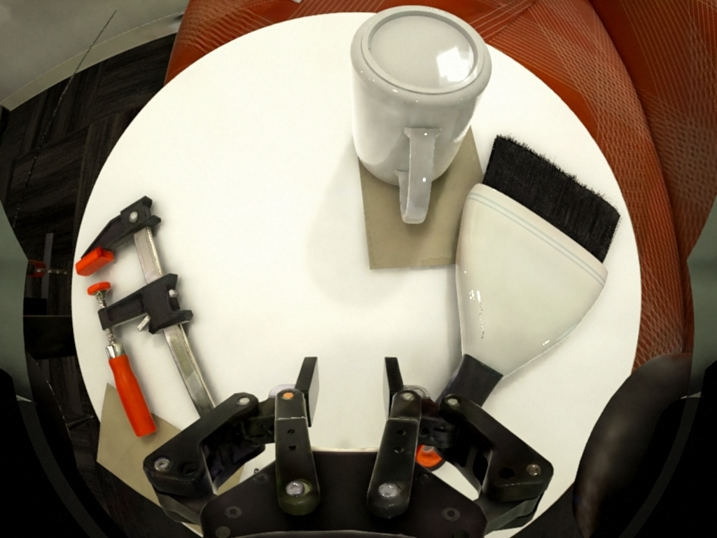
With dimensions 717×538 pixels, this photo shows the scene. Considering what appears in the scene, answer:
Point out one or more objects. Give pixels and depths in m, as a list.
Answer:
- white brush (549, 287): 0.238 m
- white mug (394, 64): 0.164 m
- bar clamp (116, 230): 0.272 m

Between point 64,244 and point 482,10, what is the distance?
1.627m

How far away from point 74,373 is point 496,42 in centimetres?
171.8

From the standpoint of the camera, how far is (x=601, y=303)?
0.267 m

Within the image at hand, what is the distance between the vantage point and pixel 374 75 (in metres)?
0.162

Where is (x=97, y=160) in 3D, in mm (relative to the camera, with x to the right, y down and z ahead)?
(-1066, -445, 1070)

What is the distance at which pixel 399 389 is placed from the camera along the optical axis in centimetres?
14.7

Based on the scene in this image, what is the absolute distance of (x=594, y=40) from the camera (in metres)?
0.599

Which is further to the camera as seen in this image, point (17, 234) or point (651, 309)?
point (17, 234)

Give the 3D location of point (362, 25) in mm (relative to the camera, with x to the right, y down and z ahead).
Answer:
(2, -143, 167)

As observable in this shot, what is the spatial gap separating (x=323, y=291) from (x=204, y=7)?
854 mm

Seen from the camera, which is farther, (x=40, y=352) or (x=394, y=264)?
(x=40, y=352)

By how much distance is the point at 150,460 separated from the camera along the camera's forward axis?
0.087 m

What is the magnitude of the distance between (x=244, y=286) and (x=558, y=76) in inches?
29.46

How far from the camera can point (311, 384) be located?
0.152 meters

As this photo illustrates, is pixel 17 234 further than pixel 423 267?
Yes

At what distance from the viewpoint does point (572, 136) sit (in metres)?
0.284

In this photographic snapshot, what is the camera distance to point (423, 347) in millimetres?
269
